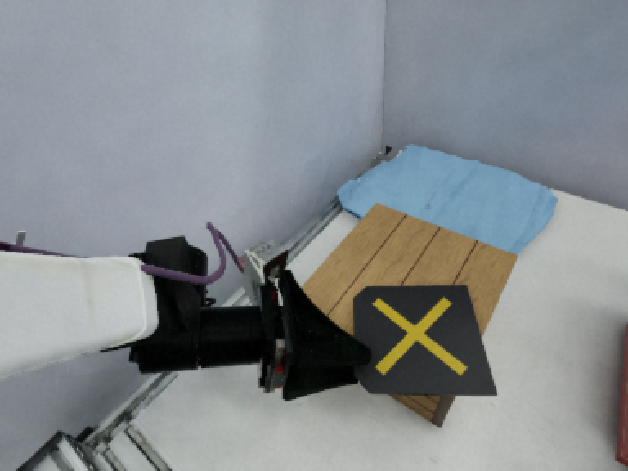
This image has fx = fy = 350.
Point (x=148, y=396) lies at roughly 49.6cm from the camera.
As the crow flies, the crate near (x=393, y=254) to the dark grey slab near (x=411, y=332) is 11.3cm.
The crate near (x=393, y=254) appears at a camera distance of 44.4cm.
